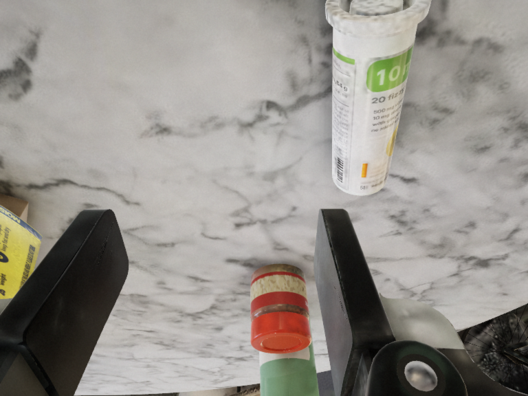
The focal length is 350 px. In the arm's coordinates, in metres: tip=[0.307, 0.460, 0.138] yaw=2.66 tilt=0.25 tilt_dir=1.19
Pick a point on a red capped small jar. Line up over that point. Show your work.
Red capped small jar: pixel (289, 291)
Going straight down, the gripper lands at: (231, 71)
Gap right in the image ≈ 0.033 m
Gap up in the image ≈ -0.158 m
Image right, in the arm's axes = (cos(yaw), sin(yaw)) = (cos(2.66), sin(2.66)) = (-0.886, 0.463)
Image up, in the arm's axes = (-sin(yaw), cos(yaw)) = (-0.463, -0.886)
Move = gap right * image right + gap up * image up = 0.033 * (-0.886, 0.463) + (-0.158) * (-0.463, -0.886) = (0.044, 0.155) m
Goal = tip + move = (0.307, 0.460) + (0.044, 0.155) = (0.351, 0.615) m
Length of the move = sqrt(0.044^2 + 0.155^2) = 0.161 m
Lined up already (within 0.02 m)? 0.161 >= 0.02, so no
